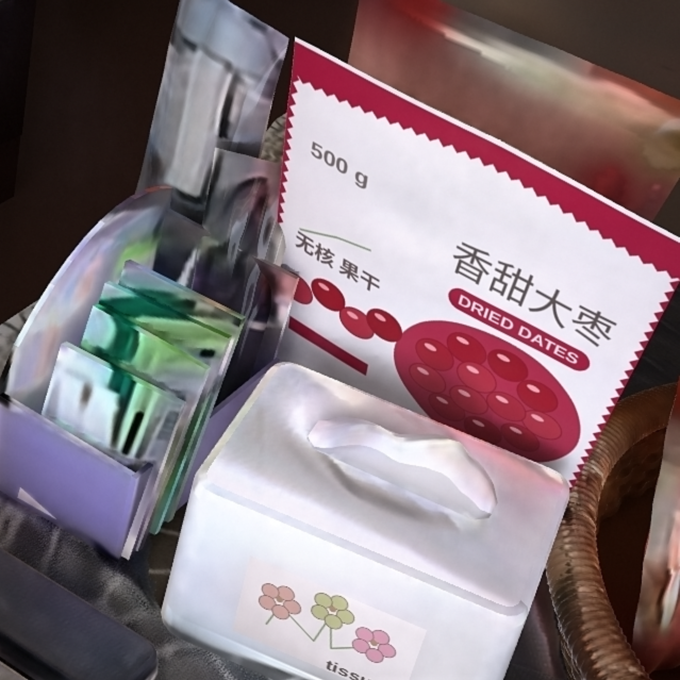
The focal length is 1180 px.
Of the point at (554, 122) and the white tissue box near (340, 479), which one is farther from the camera? Answer in JSON.
Answer:
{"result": "point at (554, 122)"}
Work out which of the green packets near (129, 359) and the point at (511, 119) is closer to the camera. Answer in JSON.
Answer:
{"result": "green packets near (129, 359)"}
What's the depth of the point at (14, 409) in this frame, in meters? Answer in JSON.
Answer:
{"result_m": 0.548}
